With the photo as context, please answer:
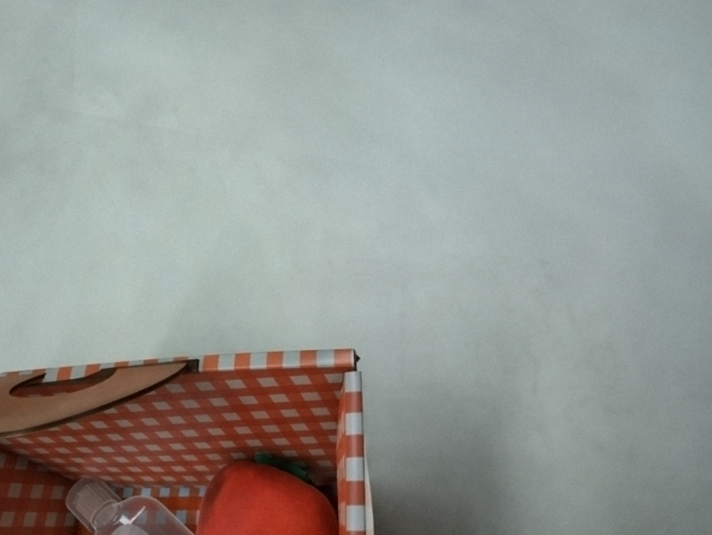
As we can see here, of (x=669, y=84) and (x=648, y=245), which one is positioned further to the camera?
(x=669, y=84)

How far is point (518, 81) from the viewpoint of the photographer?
29.7 cm

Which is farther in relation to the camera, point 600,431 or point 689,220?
point 689,220

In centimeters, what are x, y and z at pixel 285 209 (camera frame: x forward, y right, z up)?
(29.8, -4.1, 3.4)

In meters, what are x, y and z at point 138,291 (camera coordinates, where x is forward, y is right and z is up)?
(0.298, -0.128, -0.014)

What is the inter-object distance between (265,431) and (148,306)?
144mm

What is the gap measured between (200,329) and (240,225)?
6.4 centimetres

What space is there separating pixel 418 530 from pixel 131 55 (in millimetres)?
383

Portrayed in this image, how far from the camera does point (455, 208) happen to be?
0.273 metres

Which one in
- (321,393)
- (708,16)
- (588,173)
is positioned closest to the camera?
(321,393)

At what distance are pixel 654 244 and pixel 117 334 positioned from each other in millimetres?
277

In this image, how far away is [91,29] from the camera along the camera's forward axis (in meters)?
0.424

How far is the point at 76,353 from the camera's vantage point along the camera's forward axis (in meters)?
0.291

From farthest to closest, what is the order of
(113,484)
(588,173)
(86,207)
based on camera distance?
(86,207) > (588,173) > (113,484)

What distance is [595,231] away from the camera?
25.1cm

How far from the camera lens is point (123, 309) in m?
0.296

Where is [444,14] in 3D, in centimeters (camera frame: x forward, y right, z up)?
(33.2, 5.6, 16.1)

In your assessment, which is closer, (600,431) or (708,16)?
(600,431)

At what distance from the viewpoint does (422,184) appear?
0.284 metres

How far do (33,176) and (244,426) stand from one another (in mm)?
293

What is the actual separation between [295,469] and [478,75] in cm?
23.6

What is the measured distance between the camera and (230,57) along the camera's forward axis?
36.5 cm

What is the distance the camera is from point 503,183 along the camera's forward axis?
0.273 meters
